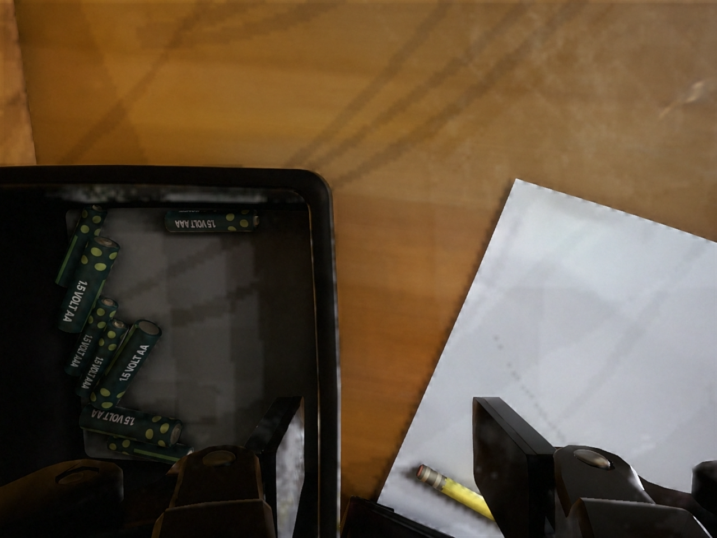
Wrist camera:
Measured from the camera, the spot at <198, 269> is 22.7 cm away.
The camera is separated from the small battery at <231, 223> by 21.2 cm.
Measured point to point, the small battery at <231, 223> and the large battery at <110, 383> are 10.2 cm apart.
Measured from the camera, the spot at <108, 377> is 22.7 cm away.
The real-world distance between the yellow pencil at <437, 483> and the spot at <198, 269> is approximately 16.7 cm.
